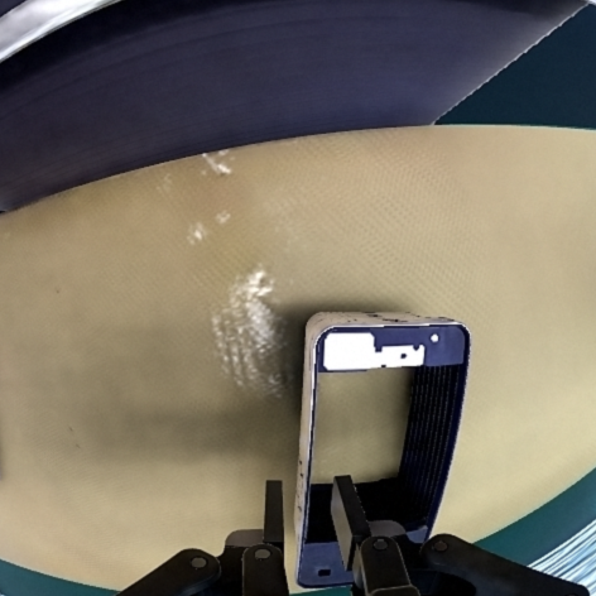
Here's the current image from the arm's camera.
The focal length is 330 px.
1. How far back from the lens is point <575, 446>?
(A) 23.5 cm (B) 14.7 cm
A
2. Find the distance between point <202, 214> and the camera.
(A) 13.3 cm (B) 19.2 cm (C) 27.7 cm
B
3. What's the camera's distance to point <77, 383>?
(A) 11.1 cm (B) 33.4 cm (C) 19.2 cm
C
4. What is the distance between the camera and point <182, 366>?
(A) 13.6 cm (B) 28.7 cm (C) 19.7 cm (D) 9.4 cm
C
5. How far are point <77, 383> and point <575, 446> from each other?
(A) 44.6 cm (B) 303.1 cm (C) 160.0 cm (D) 84.4 cm
A
6. Give me the depth of point <181, 515>.
(A) 20.5 cm (B) 36.2 cm (C) 63.9 cm
A
